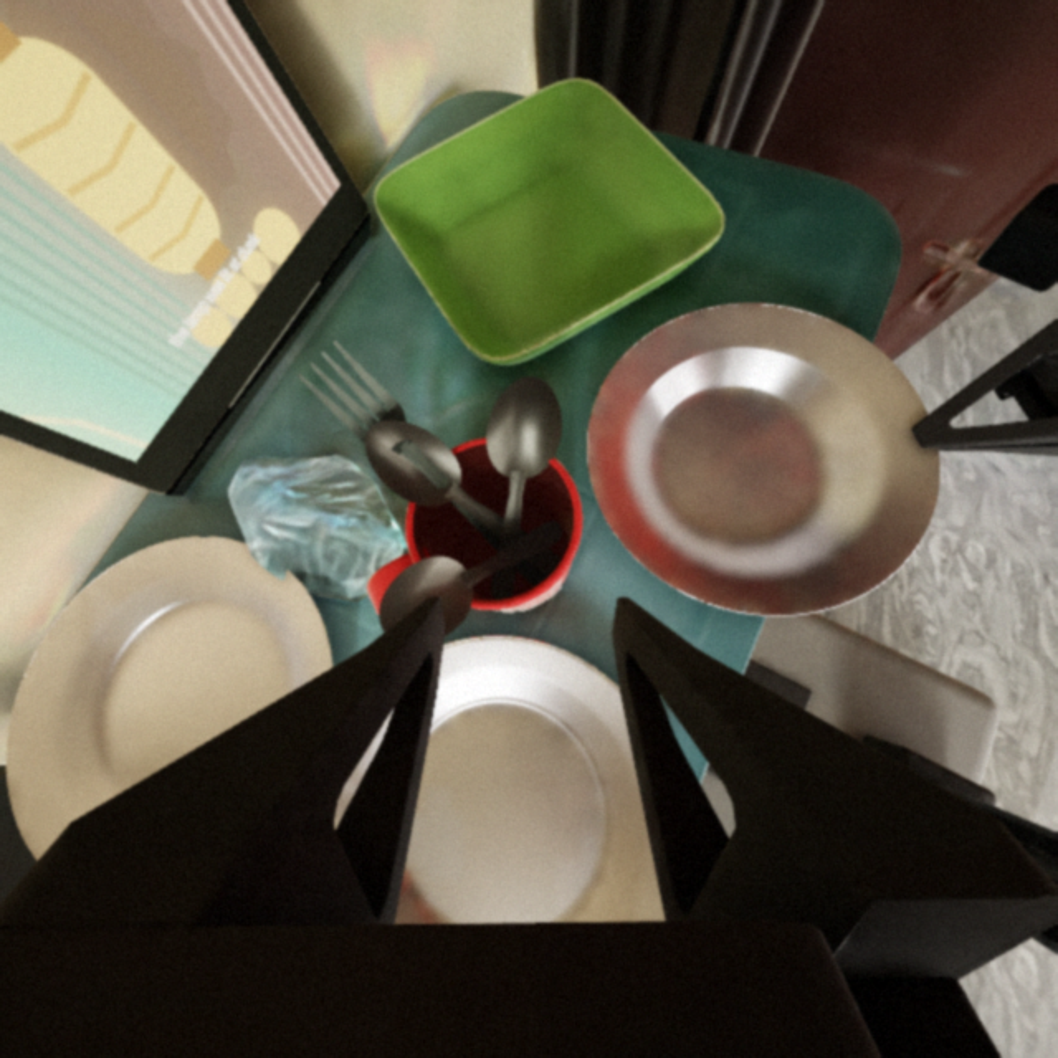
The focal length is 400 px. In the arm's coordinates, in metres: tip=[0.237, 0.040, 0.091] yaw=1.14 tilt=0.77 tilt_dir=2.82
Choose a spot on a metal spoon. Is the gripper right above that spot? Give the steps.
Metal spoon: pixel (437, 571)
Spot straight below the gripper: (549, 621)
Offset right in the image ~ -0.046 m
Offset up in the image ~ 0.021 m
Image right, in the arm's axes = (cos(yaw), sin(yaw)) = (cos(1.14), sin(1.14)) = (0.418, 0.909)
Image up, in the arm's axes = (-sin(yaw), cos(yaw)) = (-0.909, 0.418)
Move = offset right * image right + offset up * image up = -0.046 * (0.418, 0.909) + 0.021 * (-0.909, 0.418) = (-0.038, -0.033) m
Target = tip + move = (0.237, 0.040) + (-0.038, -0.033) = (0.199, 0.007) m
Distance to move = sqrt((-0.038)**2 + (-0.033)**2) = 0.050 m
Lined up (within 0.02 m)? 0.050 >= 0.02, so no
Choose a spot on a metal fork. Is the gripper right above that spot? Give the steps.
Metal fork: pixel (366, 399)
Spot straight below the gripper: (549, 621)
Offset right in the image ~ -0.074 m
Offset up in the image ~ 0.092 m
Image right, in the arm's axes = (cos(yaw), sin(yaw)) = (cos(1.14), sin(1.14)) = (0.418, 0.909)
Image up, in the arm's axes = (-sin(yaw), cos(yaw)) = (-0.909, 0.418)
Move = offset right * image right + offset up * image up = -0.074 * (0.418, 0.909) + 0.092 * (-0.909, 0.418) = (-0.115, -0.029) m
Target = tip + move = (0.237, 0.040) + (-0.115, -0.029) = (0.122, 0.011) m
Distance to move = sqrt((-0.115)**2 + (-0.029)**2) = 0.119 m
Lined up (within 0.02 m)? 0.119 >= 0.02, so no
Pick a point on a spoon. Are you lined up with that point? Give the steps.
Spoon: pixel (509, 447)
Spot straight below the gripper: (549, 621)
Offset right in the image ~ -0.016 m
Offset up in the image ~ 0.082 m
Image right, in the arm's axes = (cos(yaw), sin(yaw)) = (cos(1.14), sin(1.14)) = (0.418, 0.909)
Image up, in the arm's axes = (-sin(yaw), cos(yaw)) = (-0.909, 0.418)
Move = offset right * image right + offset up * image up = -0.016 * (0.418, 0.909) + 0.082 * (-0.909, 0.418) = (-0.081, 0.020) m
Target = tip + move = (0.237, 0.040) + (-0.081, 0.020) = (0.156, 0.060) m
Distance to move = sqrt((-0.081)**2 + 0.020**2) = 0.083 m
Lined up (within 0.02 m)? 0.083 >= 0.02, so no
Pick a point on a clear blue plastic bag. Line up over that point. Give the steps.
Clear blue plastic bag: pixel (298, 533)
Spot straight below the gripper: (549, 621)
Offset right in the image ~ -0.166 m
Offset up in the image ~ 0.057 m
Image right, in the arm's axes = (cos(yaw), sin(yaw)) = (cos(1.14), sin(1.14)) = (0.418, 0.909)
Image up, in the arm's axes = (-sin(yaw), cos(yaw)) = (-0.909, 0.418)
Move = offset right * image right + offset up * image up = -0.166 * (0.418, 0.909) + 0.057 * (-0.909, 0.418) = (-0.121, -0.127) m
Target = tip + move = (0.237, 0.040) + (-0.121, -0.127) = (0.116, -0.087) m
Distance to move = sqrt((-0.121)**2 + (-0.127)**2) = 0.175 m
Lined up before moving (within 0.02 m)? 0.175 >= 0.02, so no
